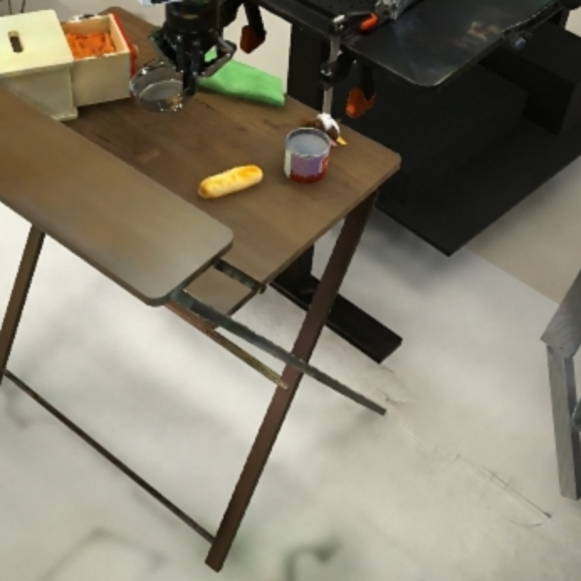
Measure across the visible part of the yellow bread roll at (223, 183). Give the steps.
Physical size ≈ 10.0 cm
Opposite edges: (198, 192), (261, 171)
Size in the image = √((261 − 198)² + (192 − 171)²) = 66 px
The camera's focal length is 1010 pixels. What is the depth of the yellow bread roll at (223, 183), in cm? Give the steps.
Depth = focal length × physical size / size in the image = 1010 × 10.0 / 66 = 153.0 cm
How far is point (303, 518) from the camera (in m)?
1.874
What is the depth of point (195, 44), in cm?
141.7
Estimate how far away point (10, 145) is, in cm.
133.4
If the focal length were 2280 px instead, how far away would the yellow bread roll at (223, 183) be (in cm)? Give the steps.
Depth = focal length × physical size / size in the image = 2280 × 10.0 / 66 = 345.5 cm
